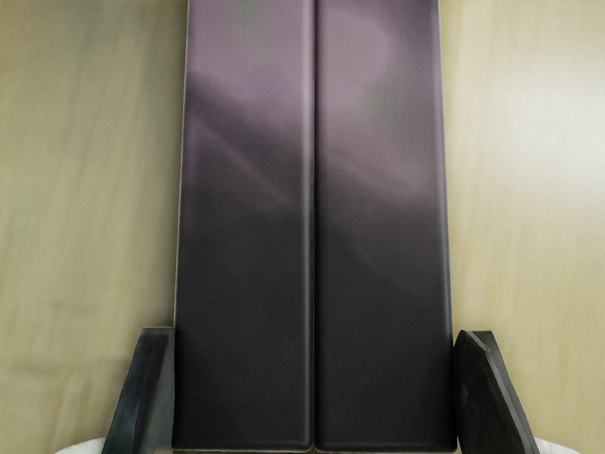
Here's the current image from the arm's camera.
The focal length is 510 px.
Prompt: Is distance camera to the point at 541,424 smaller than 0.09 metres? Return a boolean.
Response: false

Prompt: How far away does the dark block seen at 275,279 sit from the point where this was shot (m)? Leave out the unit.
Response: 0.117

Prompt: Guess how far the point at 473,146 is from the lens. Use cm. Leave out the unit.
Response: 14.5

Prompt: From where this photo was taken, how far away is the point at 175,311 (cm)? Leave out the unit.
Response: 11.7

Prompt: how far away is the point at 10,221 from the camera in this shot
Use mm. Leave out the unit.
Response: 142

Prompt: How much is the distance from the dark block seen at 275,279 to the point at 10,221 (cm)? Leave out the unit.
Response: 8.0

